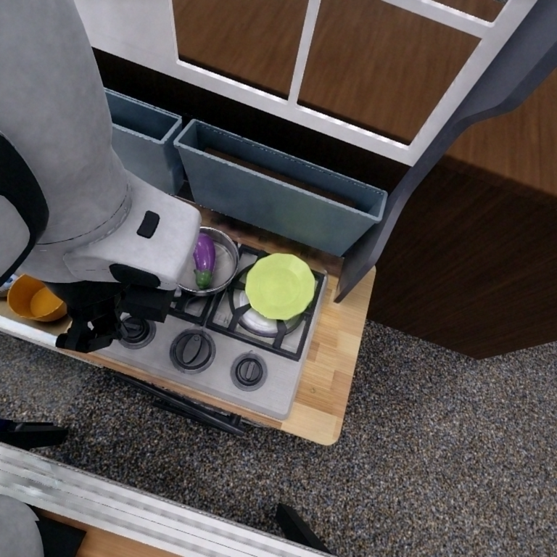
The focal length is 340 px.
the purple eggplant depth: 17.5 inches
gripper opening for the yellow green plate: 3.8 inches
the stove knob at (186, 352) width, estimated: 1.9 inches
